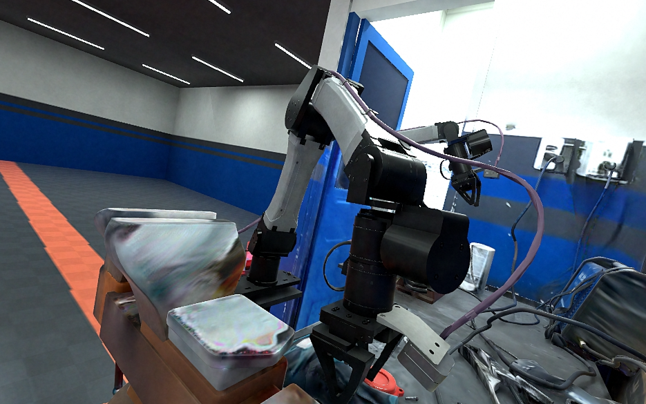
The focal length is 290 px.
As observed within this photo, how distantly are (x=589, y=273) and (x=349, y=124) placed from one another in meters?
0.881

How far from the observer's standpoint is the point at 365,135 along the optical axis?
1.073ft

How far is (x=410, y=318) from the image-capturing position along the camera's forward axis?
315 mm

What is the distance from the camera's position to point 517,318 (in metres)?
0.872

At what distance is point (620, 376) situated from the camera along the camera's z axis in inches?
28.91

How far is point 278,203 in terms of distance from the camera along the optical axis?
56.7 centimetres

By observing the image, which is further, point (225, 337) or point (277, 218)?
point (277, 218)

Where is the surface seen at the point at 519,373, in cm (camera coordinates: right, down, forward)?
(34.6, 30.2, 51.0)

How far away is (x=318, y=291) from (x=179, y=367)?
1708 millimetres

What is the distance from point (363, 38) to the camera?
1.619m

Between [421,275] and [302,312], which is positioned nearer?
[421,275]

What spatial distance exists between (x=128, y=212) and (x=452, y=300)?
2.960 ft

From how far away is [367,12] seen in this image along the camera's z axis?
155.4 cm

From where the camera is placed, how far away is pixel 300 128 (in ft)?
1.644

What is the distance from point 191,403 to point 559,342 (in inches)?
34.28

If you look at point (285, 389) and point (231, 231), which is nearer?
point (285, 389)

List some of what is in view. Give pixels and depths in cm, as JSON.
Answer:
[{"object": "grey cable", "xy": [573, 378], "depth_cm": 52.7}]

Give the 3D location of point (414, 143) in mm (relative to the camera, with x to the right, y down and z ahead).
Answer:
(112, -71, 352)
